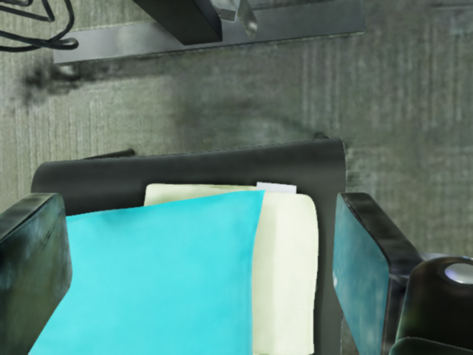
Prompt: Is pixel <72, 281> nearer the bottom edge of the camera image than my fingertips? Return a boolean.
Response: true

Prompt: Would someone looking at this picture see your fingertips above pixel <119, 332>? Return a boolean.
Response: true

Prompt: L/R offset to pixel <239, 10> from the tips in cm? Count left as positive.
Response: -1.0

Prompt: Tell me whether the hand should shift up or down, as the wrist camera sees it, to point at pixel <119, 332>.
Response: down

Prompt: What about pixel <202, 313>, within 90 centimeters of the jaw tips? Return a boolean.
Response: true

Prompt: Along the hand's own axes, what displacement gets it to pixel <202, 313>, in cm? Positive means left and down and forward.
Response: [2.6, 22.2, 32.5]

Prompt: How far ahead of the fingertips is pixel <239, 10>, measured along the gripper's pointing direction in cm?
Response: 32.1

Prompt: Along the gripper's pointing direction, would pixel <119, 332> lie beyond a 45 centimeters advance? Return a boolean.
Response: false

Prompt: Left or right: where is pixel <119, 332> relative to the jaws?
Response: left

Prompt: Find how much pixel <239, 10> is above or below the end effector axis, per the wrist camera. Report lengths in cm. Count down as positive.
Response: -6.3

